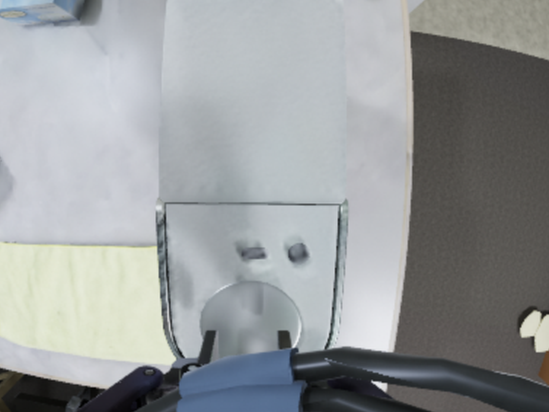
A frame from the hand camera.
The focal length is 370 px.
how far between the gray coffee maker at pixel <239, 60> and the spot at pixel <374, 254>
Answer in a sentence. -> distance from the gray coffee maker at pixel <239, 60> to the spot at pixel <374, 254> is roughly 0.403 metres
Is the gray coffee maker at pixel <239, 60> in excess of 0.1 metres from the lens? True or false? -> True
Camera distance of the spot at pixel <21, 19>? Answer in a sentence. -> The spot at pixel <21, 19> is at a depth of 0.428 metres.
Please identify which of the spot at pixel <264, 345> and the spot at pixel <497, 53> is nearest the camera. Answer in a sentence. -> Of the spot at pixel <264, 345> and the spot at pixel <497, 53>, the shallower in depth is the spot at pixel <264, 345>.
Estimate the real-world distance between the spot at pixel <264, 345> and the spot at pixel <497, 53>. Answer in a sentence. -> The actual distance between the spot at pixel <264, 345> and the spot at pixel <497, 53> is close to 1.514 metres.
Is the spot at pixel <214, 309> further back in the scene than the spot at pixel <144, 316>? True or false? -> False
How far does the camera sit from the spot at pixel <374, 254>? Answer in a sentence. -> The spot at pixel <374, 254> is at a depth of 0.531 metres.
